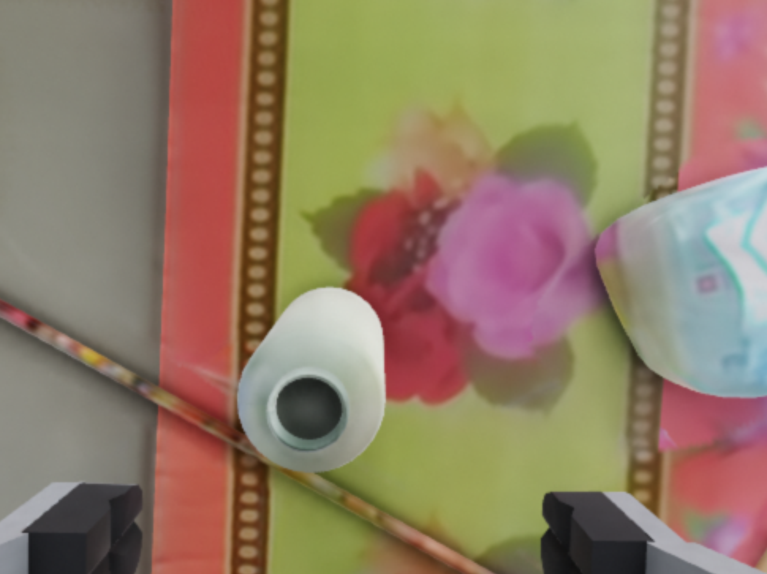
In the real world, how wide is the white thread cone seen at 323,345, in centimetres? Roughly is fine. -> That'd be about 5 cm.
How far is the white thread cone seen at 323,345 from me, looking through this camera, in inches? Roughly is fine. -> Roughly 5 in from the viewpoint.
